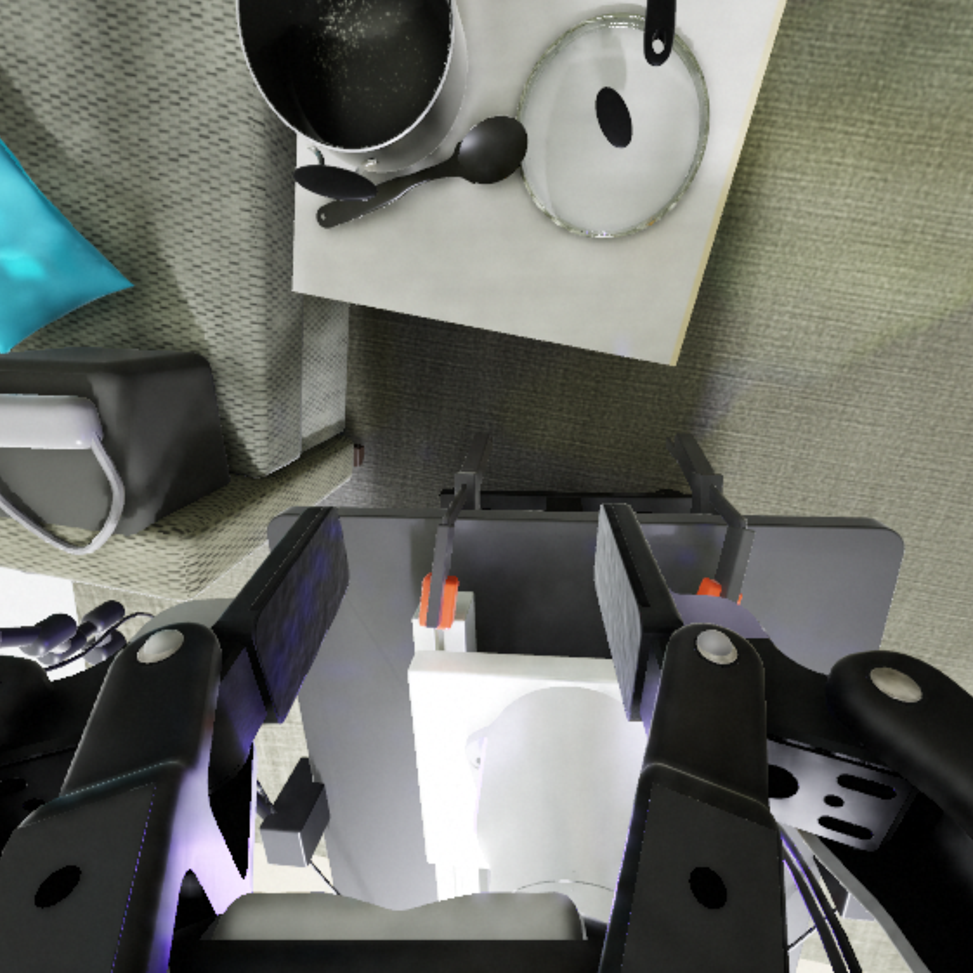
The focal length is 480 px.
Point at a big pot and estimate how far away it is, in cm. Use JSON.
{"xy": [378, 44], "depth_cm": 57.2}
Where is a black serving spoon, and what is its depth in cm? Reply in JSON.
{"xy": [503, 150], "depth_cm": 58.5}
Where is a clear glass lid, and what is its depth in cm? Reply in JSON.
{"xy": [592, 115], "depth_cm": 55.0}
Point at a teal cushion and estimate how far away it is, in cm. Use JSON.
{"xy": [16, 292], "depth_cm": 64.3}
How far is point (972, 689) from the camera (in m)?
1.27
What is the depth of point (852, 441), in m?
1.10
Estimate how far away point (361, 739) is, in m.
0.56
